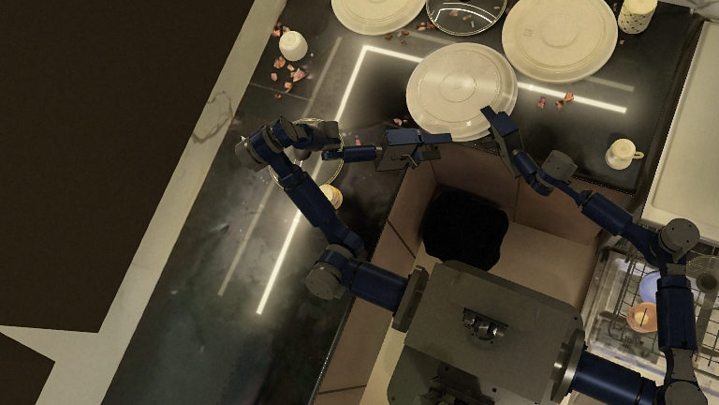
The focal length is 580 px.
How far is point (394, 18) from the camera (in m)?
1.757
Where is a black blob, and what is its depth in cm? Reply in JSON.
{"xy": [465, 233], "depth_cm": 238.5}
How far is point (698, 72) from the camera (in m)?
1.539
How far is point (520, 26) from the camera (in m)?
1.652
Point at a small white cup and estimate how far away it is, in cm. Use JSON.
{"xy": [621, 157], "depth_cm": 145.1}
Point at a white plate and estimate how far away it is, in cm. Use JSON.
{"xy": [447, 89], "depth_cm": 163.3}
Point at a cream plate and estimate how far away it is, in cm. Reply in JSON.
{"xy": [574, 29], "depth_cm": 161.4}
